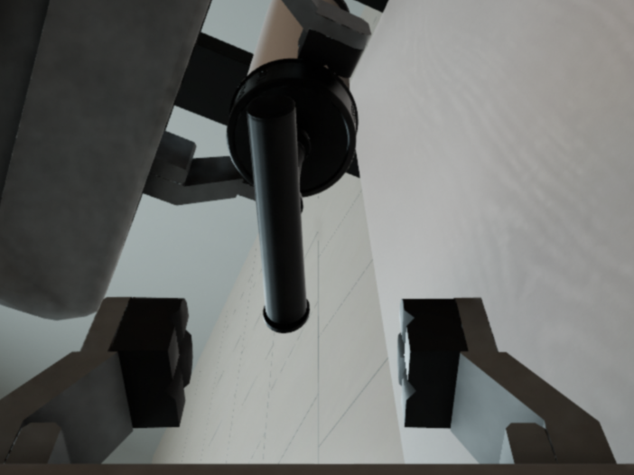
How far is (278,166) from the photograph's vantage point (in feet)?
0.54

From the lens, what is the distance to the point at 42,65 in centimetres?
21.1

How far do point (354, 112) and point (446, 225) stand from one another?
0.32 meters

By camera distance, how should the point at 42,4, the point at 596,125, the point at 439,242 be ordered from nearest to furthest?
the point at 42,4 → the point at 596,125 → the point at 439,242

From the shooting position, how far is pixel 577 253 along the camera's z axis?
0.36m

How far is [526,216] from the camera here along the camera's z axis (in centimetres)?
42.0

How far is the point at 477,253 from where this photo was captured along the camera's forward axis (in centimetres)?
46.4

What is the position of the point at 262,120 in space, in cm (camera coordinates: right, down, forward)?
(-1.2, -2.5, 16.0)

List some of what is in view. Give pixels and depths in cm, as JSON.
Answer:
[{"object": "white air pump", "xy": [316, 146], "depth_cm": 21.5}]

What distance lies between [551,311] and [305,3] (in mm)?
218

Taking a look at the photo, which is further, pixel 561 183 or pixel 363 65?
pixel 363 65

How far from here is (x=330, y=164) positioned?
0.22m

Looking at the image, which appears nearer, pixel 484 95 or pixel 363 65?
pixel 484 95

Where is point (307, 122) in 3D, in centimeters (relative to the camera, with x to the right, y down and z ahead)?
(-0.3, -3.3, 21.1)

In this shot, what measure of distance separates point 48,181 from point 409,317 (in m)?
0.14

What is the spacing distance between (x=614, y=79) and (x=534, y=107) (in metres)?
0.08

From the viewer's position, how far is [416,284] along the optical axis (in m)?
0.54

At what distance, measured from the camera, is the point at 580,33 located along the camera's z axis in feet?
1.43
